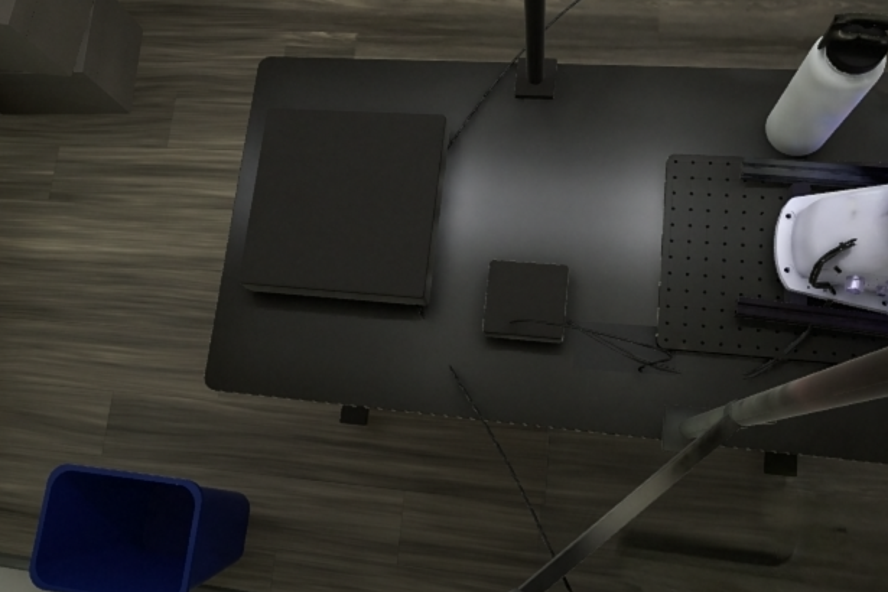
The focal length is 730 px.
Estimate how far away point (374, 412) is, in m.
1.938
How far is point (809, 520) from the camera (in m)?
1.730
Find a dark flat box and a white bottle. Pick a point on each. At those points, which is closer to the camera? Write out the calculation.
Dark flat box: at (364, 184), depth ≈ 114.6 cm
White bottle: at (794, 126), depth ≈ 103.3 cm
Depths: 103.3 < 114.6
Answer: white bottle
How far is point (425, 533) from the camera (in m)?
1.858
